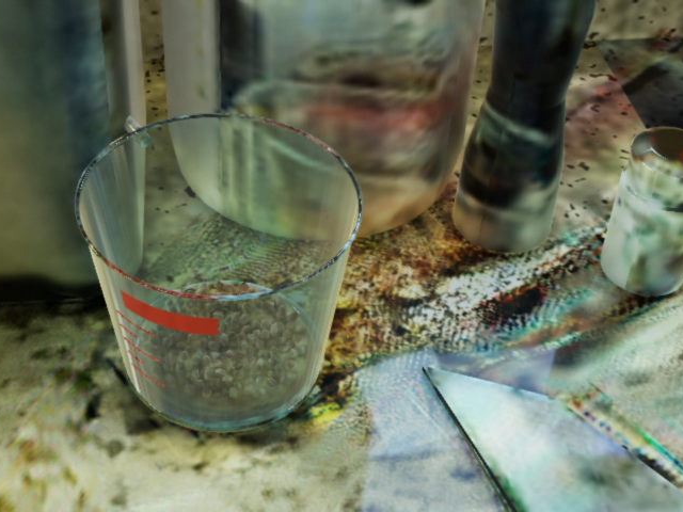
From where the picture was taken, the salt shaker seen at column 644, row 219 is about 0.570 metres away.
From where the picture was taken, the pepper mill seen at column 498, row 140 is about 0.578 metres away.
From where the picture was taken, the glass measuring cup seen at column 263, row 240 is about 0.565 metres away.
From where the picture was taken, pixel column 330, row 60 is about 0.536 metres away.
From where the picture was taken, pixel column 528, row 276 is about 0.607 metres away.
From where the picture was taken, pixel column 355, row 49 is about 0.534 metres away.
The straight-line distance between pixel column 528, row 276 and the salt shaker seen at column 644, row 219 is 0.069 metres.
